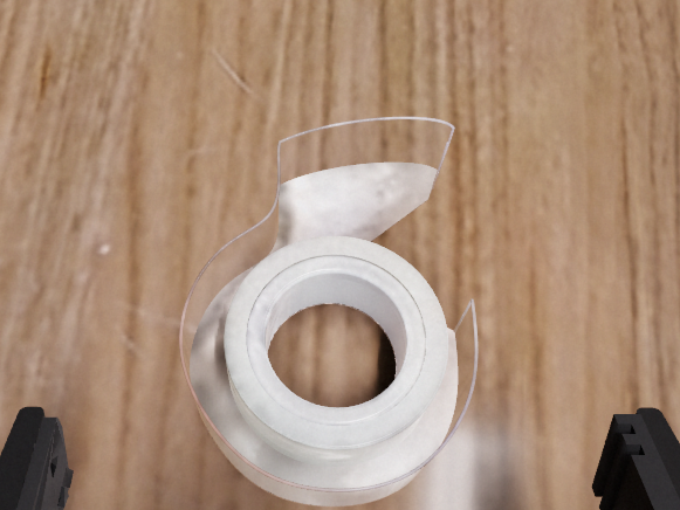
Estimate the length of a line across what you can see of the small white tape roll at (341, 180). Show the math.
Real span ≈ 8.1 cm
Opposite edges: (304, 131), (347, 506)
Apparent span = √((347 − 304)² + (506 − 131)²) = 377 px
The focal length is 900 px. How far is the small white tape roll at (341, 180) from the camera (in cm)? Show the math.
Distance = focal length × real span ÷ apparent span = 900 × 8.1 ÷ 377 = 19.3 cm
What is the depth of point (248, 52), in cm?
22.8
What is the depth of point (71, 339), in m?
0.198
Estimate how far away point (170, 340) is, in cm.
19.8
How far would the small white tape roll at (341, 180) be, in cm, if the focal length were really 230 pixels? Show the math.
Distance = focal length × real span ÷ apparent span = 230 × 8.1 ÷ 377 = 4.9 cm
